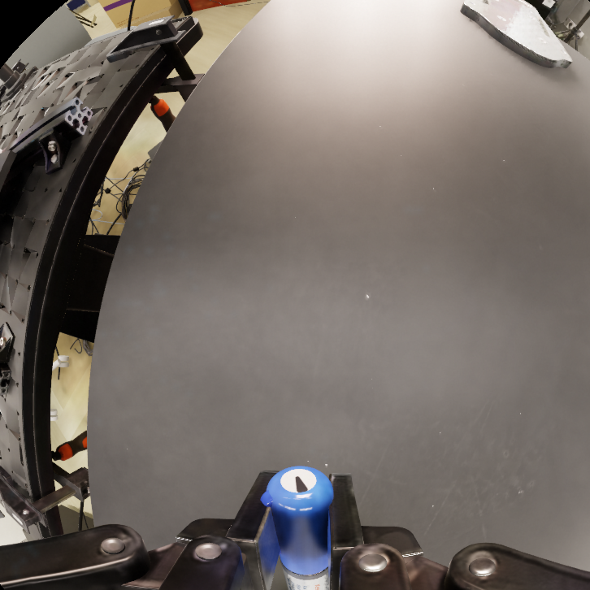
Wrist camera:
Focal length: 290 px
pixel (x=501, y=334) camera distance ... 172mm
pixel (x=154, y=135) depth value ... 1117mm
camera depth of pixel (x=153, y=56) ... 207mm
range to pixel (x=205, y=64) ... 1162mm
